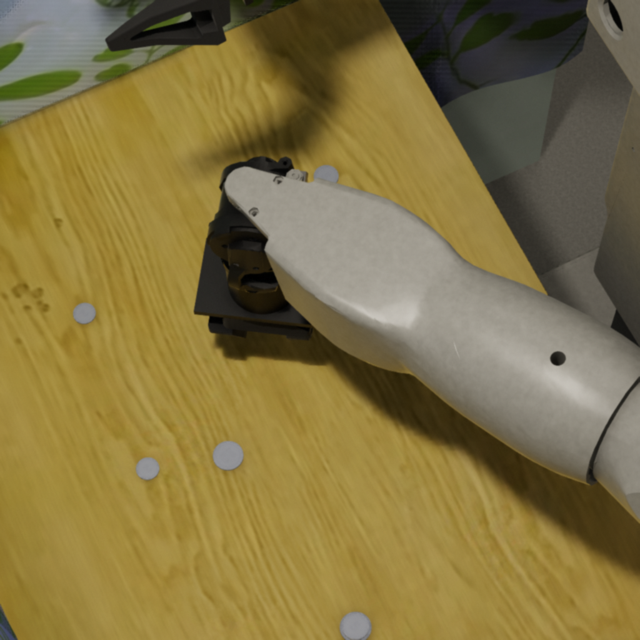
**Camera distance of the round grey disc at (230, 453)?**
approximately 1.61 m

**Camera distance of the spot at pixel (133, 24)?**
approximately 1.26 m

**Camera distance of the spot at pixel (468, 9)?**
approximately 1.99 m

